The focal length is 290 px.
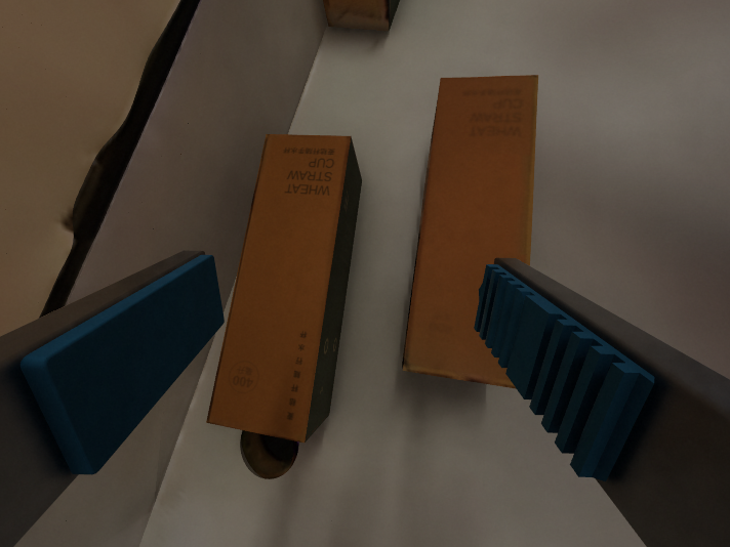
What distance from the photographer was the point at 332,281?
20.0cm

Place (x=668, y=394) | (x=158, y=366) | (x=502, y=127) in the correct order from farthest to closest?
(x=502, y=127) → (x=158, y=366) → (x=668, y=394)

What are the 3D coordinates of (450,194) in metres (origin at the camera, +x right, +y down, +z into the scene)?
(0.056, -0.052, 0.194)

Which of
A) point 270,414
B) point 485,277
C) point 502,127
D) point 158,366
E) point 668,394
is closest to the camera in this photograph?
point 668,394

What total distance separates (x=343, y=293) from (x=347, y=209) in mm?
69

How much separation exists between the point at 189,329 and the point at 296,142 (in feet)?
0.606

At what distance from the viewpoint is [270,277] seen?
7.73 inches

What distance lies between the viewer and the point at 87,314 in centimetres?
4.5

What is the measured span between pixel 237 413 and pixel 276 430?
28 millimetres

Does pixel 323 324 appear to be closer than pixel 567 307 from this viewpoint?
No

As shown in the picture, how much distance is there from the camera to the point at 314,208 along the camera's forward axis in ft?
0.665

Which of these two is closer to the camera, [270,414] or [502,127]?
[270,414]

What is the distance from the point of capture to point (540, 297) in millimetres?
60

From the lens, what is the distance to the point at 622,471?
0.042 meters

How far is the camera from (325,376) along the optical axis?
20.7 cm

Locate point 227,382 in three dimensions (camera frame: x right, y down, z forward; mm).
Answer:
(-90, 71, 185)

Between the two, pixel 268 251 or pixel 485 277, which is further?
pixel 268 251

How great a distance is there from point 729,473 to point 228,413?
20.7 centimetres

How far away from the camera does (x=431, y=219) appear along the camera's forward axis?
19.2 cm

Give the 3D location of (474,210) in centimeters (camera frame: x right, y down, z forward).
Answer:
(7.0, -4.1, 19.0)

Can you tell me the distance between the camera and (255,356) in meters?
0.186

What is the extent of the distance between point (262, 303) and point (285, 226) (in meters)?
0.055

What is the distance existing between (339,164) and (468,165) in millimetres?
87
